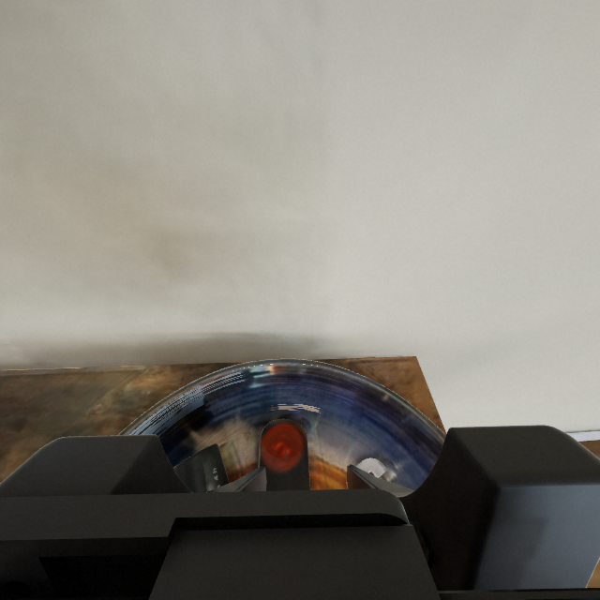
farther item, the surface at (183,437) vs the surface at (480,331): the surface at (480,331)
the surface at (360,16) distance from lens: 0.078 meters
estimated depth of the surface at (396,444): 0.201 meters
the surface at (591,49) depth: 0.088 meters
